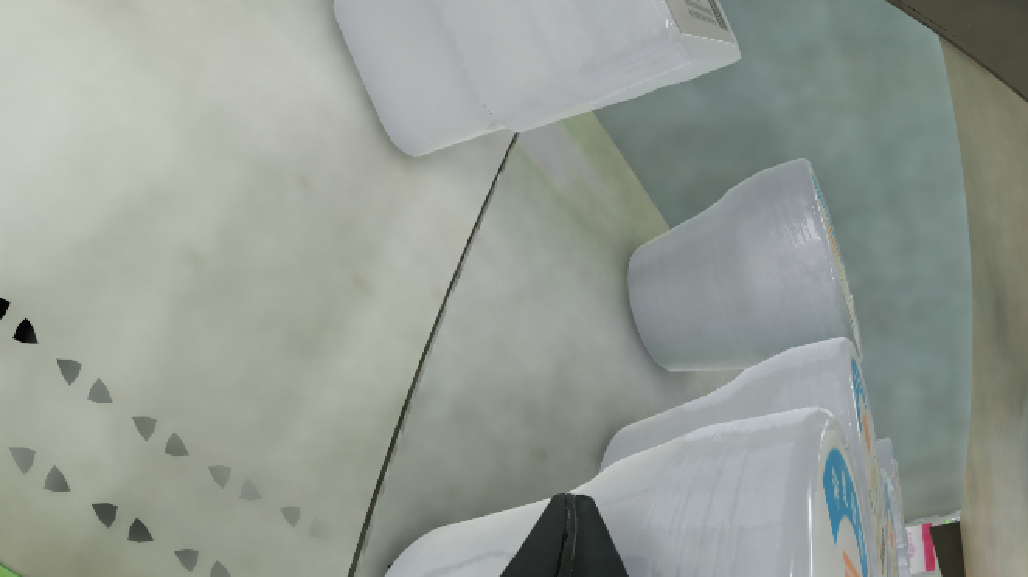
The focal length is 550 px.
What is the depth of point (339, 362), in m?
0.168
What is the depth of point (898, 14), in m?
0.308
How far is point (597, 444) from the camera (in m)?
0.291
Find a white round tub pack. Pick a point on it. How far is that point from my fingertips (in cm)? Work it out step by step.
Where the fingertips would meet: at (567, 523), depth ≈ 9.5 cm
White round tub pack: at (778, 256), depth ≈ 29.5 cm
Ahead = object depth − fingertip depth = 29.5 − 9.5 = 20.0 cm
Right of the fingertips ≈ 10.8 cm
Down from the fingertips ≈ -6.8 cm
Total distance = √(ahead² + right² + down²) = √(20.0² + 10.8² + (-6.8)²) = 23.7 cm
